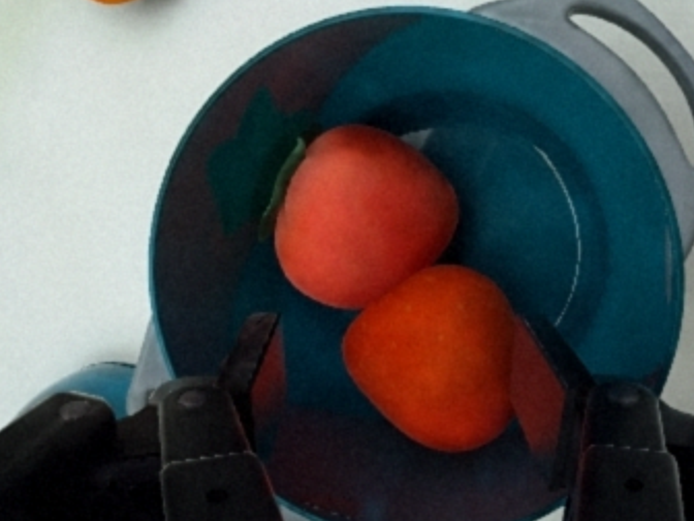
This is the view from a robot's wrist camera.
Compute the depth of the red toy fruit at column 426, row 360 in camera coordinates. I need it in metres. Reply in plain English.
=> Seen from the camera, the red toy fruit at column 426, row 360 lies at a depth of 0.145 m.
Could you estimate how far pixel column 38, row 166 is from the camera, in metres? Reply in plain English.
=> The camera sees pixel column 38, row 166 at a depth of 0.241 m.
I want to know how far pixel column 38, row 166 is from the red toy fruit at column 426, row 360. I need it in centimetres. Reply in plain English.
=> Between pixel column 38, row 166 and the red toy fruit at column 426, row 360, the distance is 19.9 cm.
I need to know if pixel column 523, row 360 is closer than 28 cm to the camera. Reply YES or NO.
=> YES
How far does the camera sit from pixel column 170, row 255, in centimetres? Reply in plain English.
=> The distance from the camera to pixel column 170, row 255 is 13.6 cm.
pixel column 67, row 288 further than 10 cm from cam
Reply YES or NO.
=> YES
